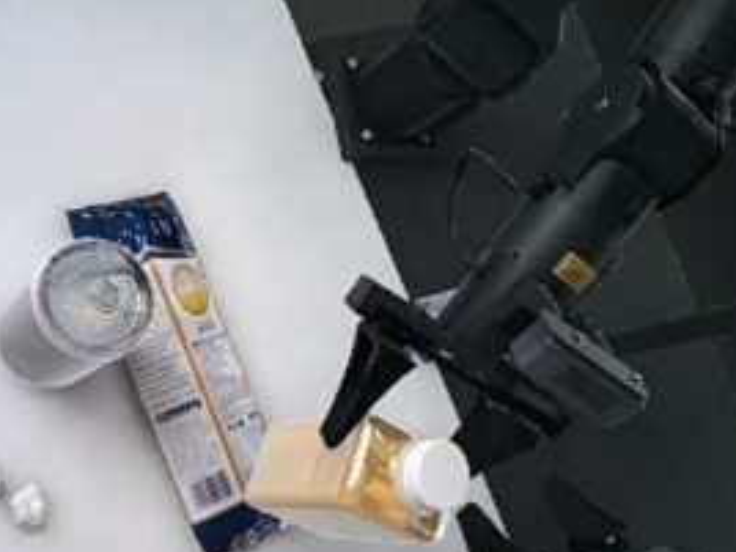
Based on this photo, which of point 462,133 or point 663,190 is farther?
point 462,133

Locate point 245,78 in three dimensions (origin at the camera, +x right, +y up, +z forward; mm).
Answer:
(-110, 173, 723)

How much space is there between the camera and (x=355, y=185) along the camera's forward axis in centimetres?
76.8

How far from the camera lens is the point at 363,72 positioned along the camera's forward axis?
76.9 centimetres

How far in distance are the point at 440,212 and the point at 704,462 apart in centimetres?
45.1

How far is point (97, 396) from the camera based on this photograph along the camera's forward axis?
0.559 m

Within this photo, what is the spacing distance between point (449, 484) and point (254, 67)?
44.7cm

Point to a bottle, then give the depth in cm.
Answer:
[352,506], 43.1 cm

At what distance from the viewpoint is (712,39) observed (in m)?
0.443

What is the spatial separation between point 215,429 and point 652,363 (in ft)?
1.901

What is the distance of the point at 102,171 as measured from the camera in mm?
613

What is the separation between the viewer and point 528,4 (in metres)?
0.657

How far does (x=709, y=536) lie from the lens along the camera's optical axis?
949 millimetres

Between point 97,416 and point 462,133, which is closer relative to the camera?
point 97,416

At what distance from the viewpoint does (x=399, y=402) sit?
729 mm

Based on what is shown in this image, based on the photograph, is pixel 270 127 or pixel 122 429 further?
pixel 270 127

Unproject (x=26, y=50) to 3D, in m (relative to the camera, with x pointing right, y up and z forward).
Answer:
(-0.261, 0.171, 0.602)

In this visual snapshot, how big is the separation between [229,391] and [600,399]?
292 millimetres
